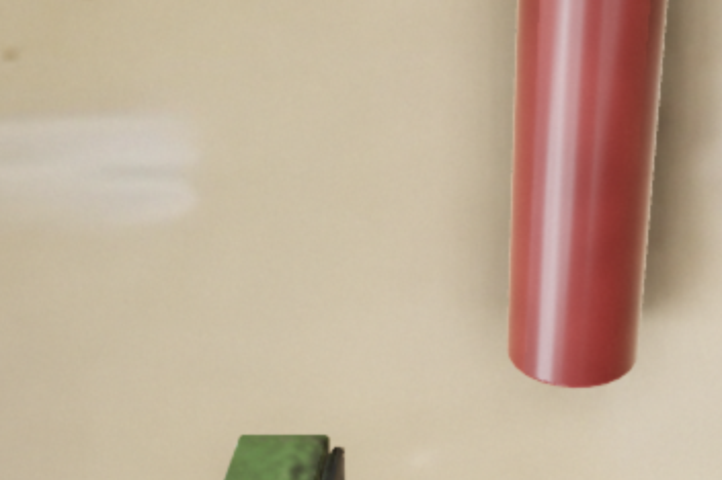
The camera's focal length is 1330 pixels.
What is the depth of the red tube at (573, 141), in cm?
15.8
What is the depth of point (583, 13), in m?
0.15
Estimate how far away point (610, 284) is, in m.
0.17
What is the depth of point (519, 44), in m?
0.15
